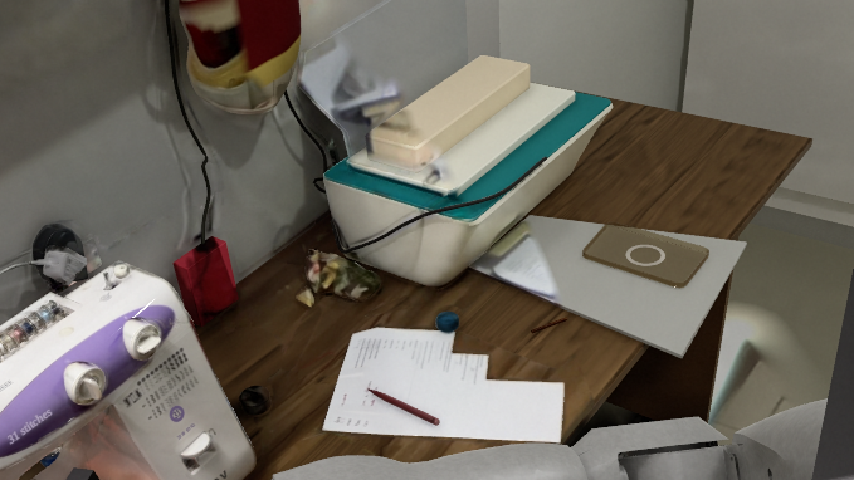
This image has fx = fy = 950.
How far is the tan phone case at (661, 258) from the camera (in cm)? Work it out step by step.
Real size: about 16.9 cm
Endpoints: (592, 239), (699, 269)
Size in the image = sqrt((699 - 592)^2 + (269 - 239)^2) = 111 px
Depth = focal length * real size / size in the image = 950 * 16.9 / 111 = 144.6 cm
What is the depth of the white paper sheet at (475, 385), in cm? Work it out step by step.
Real size: about 29.7 cm
Endpoints: (338, 378), (564, 390)
Size in the image = sqrt((564 - 338)^2 + (390 - 378)^2) = 226 px
Depth = focal length * real size / size in the image = 950 * 29.7 / 226 = 124.8 cm
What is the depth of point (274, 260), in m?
1.52
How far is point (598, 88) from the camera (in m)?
2.35
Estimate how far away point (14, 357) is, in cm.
92.4
